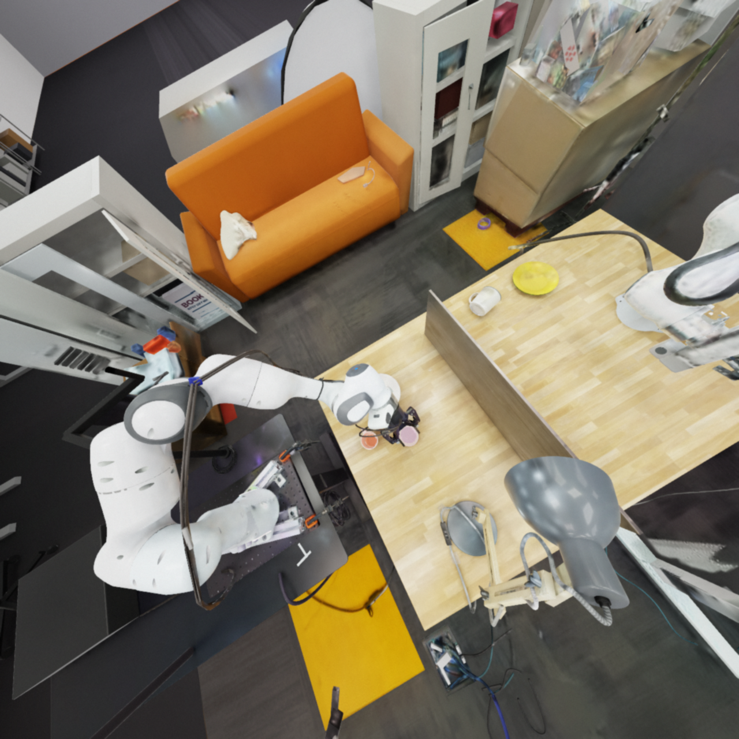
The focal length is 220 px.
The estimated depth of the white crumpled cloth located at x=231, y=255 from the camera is 178.6 cm.
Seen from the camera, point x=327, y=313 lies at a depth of 196.6 cm.
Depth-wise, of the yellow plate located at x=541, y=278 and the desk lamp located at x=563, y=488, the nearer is the desk lamp.
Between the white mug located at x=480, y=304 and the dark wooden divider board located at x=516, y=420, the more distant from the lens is the white mug.
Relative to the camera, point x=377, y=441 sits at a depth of 78.1 cm.
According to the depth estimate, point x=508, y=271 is 97.5 cm from the camera.
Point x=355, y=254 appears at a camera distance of 212.9 cm.
